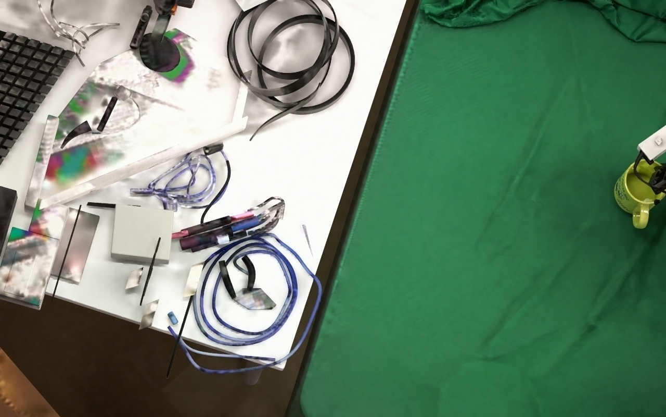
[INFO] the blue cable at 274,328 z distance from camera: 4.23 m
[INFO] the black coiled strip at 287,110 z distance from camera: 4.28 m
[INFO] the point at 60,367 z distance from camera: 4.89 m
[INFO] the purple cable at 149,191 z distance from camera: 4.25 m
[INFO] the point at 592,191 z distance from camera: 4.33 m
